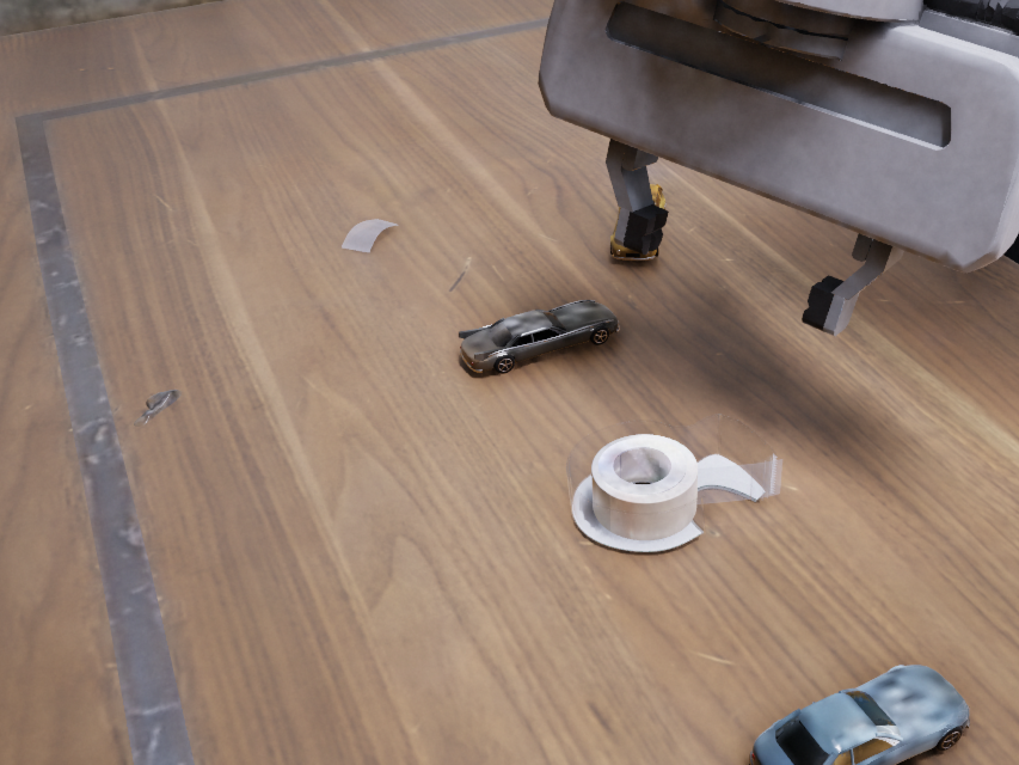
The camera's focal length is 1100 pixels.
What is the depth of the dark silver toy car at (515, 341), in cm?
56.1
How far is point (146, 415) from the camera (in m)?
0.514
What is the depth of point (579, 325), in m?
0.544
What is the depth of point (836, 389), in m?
0.513
